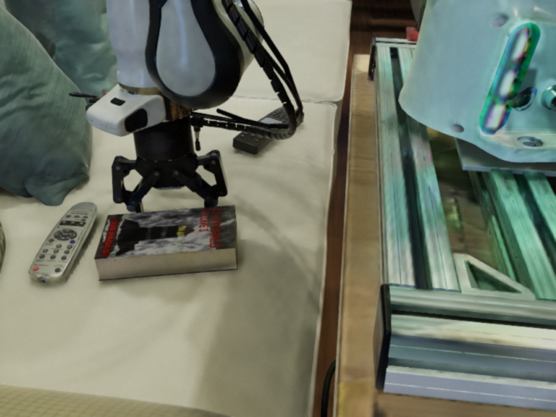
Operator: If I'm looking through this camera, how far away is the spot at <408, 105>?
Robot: 19.2 in
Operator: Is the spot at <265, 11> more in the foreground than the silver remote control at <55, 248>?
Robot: no
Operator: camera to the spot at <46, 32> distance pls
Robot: 47.5 in
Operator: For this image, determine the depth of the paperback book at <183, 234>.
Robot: 32.1 in
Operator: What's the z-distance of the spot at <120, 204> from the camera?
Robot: 37.6 in
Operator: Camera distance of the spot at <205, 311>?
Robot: 28.9 in
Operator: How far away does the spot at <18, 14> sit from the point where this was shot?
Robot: 47.5 in
